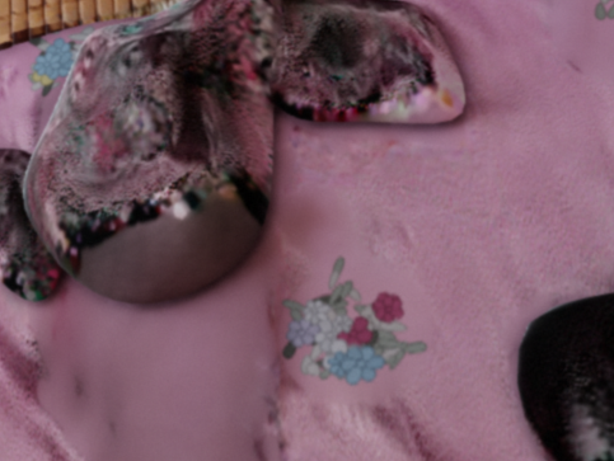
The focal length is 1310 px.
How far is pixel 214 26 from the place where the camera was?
1.413 metres

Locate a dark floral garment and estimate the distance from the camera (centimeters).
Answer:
(179, 106), 135.8 centimeters

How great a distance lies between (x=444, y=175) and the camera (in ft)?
4.405

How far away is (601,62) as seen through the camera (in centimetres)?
136.9

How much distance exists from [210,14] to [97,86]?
146 millimetres

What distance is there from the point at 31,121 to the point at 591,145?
61.5 centimetres

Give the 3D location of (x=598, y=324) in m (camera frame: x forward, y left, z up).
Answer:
(1.192, -0.255, -0.083)

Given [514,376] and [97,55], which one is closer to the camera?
[514,376]

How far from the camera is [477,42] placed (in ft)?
4.635

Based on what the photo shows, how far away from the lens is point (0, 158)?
1.457m

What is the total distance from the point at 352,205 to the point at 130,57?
284 millimetres

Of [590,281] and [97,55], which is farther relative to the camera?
[97,55]

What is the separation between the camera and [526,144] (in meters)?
1.341

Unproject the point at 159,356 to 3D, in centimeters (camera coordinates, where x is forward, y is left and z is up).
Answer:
(131.5, 14.8, -12.7)

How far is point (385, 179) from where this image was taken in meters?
1.355

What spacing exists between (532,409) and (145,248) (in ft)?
1.328

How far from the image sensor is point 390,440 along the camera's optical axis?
4.019ft
